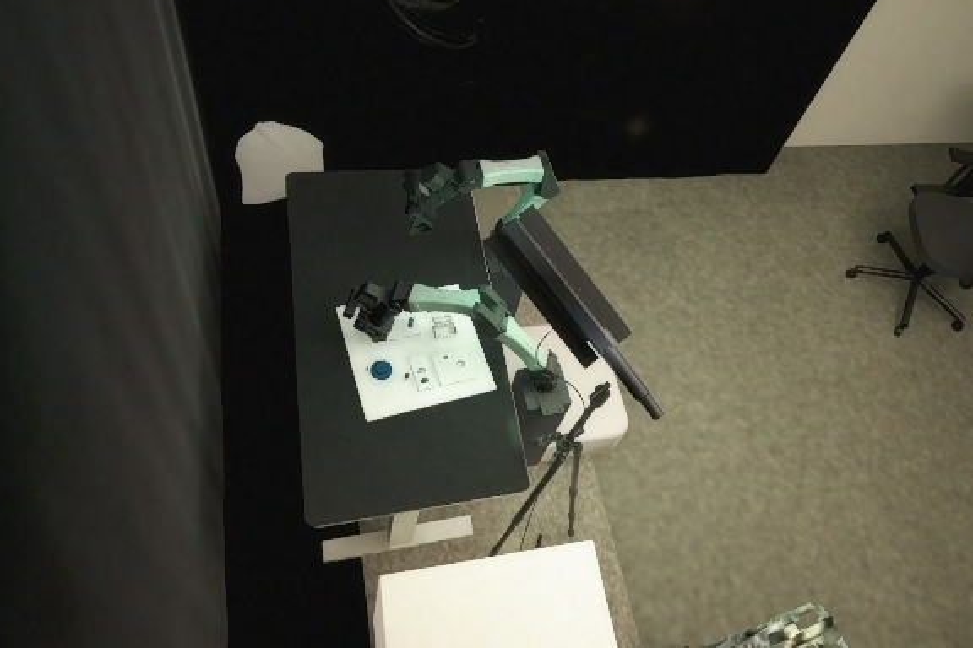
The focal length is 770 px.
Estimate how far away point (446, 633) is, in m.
2.048
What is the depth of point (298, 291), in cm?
231.4
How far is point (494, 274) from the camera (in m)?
2.540
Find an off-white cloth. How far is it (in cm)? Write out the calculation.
Position in the image: (276, 142)
Edges: (240, 166), (322, 152)
Size in the image = sqrt((322 - 240)^2 + (166 - 152)^2) = 83 px
True size: about 32.7 cm
Depth = focal length * true size / size in the image = 770 * 32.7 / 83 = 303.4 cm
